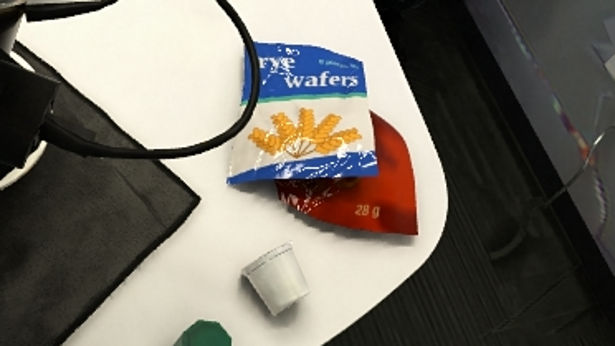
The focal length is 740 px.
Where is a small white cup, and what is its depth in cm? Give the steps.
Position in the image: (281, 262)
Endpoints: (264, 254), (294, 303)
Size in pixels = √((294 - 264)² + (303 - 254)²) = 57 px
Real size ≈ 4.7 cm
Distance from the camera = focal length · real size / size in pixels = 740 · 4.7 / 57 = 61.0 cm
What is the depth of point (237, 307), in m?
0.617
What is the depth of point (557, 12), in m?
2.042
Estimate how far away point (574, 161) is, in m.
1.981
